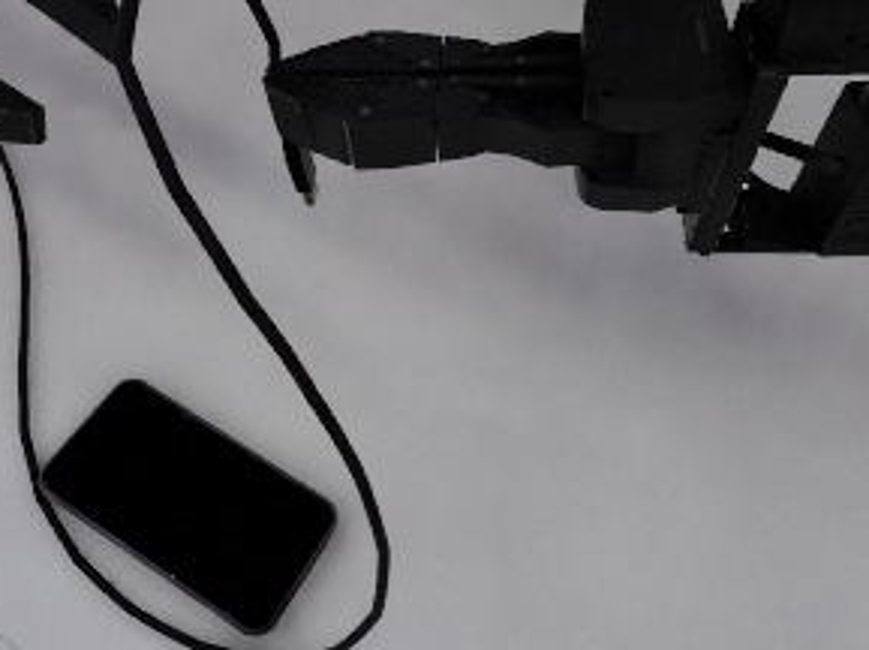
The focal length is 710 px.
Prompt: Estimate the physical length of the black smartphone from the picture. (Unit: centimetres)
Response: approx. 15.3 cm

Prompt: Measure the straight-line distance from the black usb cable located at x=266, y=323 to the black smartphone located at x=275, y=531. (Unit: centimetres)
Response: approx. 19.6 cm

